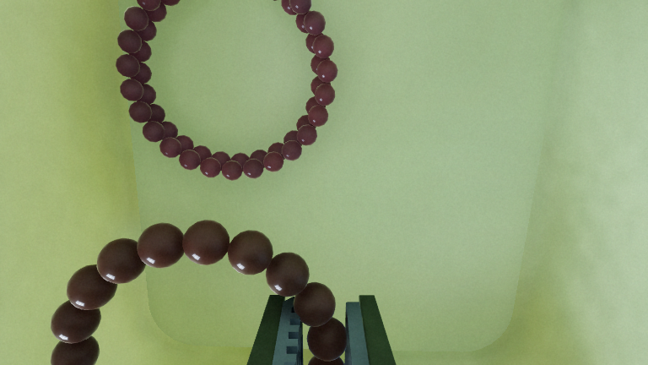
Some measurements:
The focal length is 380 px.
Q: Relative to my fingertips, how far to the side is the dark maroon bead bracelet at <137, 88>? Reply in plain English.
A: Roughly 5.0 cm to the left for the dark maroon bead bracelet at <137, 88>.
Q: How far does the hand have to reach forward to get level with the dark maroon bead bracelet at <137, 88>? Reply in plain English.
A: Approx. 3.2 cm.
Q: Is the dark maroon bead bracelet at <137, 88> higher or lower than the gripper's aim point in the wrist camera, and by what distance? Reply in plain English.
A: Moving 5.6 cm up aligns it.
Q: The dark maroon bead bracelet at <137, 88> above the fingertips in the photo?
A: Yes.
